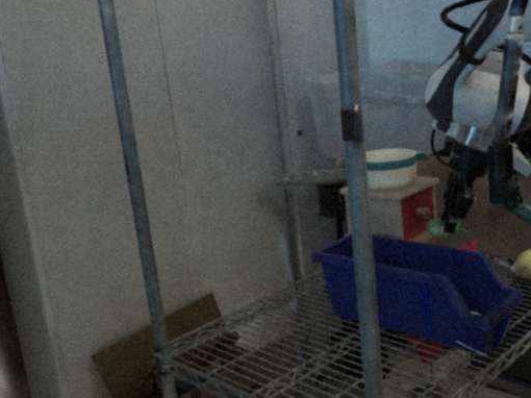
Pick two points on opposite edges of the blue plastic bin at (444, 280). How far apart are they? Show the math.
True size ≈ 17.6 cm
Opposite edges: (435, 341), (450, 247)
Size in pixels = √((450 − 435)² + (341 − 247)²) = 95 px
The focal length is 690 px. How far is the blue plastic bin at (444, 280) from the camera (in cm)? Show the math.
Distance = focal length × true size ÷ size in pixels = 690 × 17.6 ÷ 95 = 127.8 cm
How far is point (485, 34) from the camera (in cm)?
104.8
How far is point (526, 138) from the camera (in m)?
1.65
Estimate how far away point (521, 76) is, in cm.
118.8
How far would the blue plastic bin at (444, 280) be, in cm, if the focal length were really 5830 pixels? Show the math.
Distance = focal length × true size ÷ size in pixels = 5830 × 17.6 ÷ 95 = 1080.1 cm
